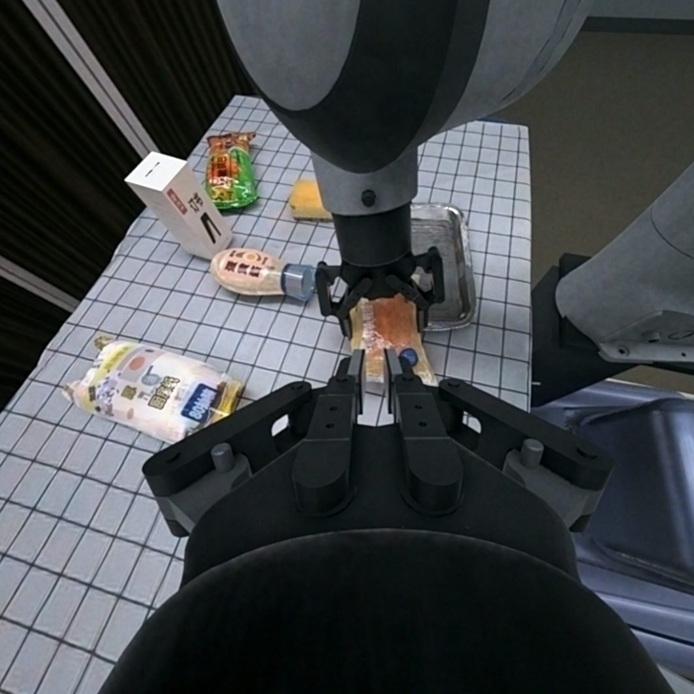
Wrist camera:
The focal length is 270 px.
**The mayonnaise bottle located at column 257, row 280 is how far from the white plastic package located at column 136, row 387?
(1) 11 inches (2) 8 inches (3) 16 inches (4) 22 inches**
2

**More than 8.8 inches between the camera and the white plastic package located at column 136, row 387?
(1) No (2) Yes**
2

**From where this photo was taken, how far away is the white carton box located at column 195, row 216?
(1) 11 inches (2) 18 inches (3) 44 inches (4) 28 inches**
2

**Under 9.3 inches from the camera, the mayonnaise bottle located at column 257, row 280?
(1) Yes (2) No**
2

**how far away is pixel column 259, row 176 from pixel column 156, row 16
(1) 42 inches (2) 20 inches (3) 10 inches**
2

